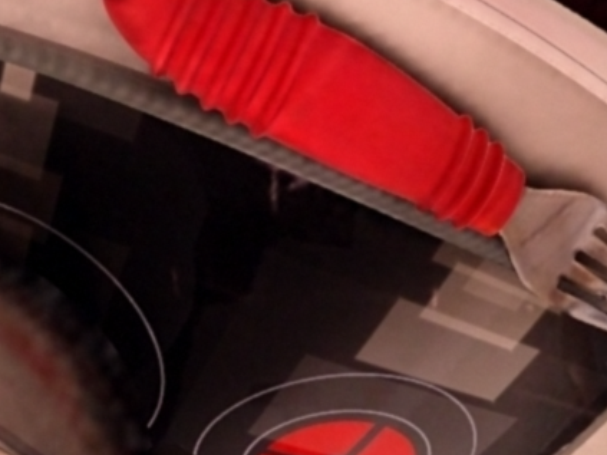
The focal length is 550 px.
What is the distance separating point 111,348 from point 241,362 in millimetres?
40

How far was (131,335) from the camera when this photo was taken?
130 mm

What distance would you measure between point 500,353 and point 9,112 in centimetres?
13.4

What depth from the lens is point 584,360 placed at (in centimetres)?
14.4

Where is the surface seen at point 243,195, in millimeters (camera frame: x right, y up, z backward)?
(-12, 6, -111)

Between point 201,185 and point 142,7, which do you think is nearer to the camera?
point 142,7

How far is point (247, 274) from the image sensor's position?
0.12 meters

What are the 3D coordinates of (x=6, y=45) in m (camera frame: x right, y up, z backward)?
(-0.056, 0.036, -0.090)

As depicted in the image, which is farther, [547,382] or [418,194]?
[547,382]

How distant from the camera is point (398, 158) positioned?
0.327 ft

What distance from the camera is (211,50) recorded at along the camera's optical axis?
0.285 feet

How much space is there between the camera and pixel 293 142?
0.10 metres

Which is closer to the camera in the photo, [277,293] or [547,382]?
[277,293]

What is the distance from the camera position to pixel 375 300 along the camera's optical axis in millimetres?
127

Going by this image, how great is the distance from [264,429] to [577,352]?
0.09 meters

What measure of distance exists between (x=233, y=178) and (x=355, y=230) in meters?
0.03

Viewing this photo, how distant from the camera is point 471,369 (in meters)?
0.14
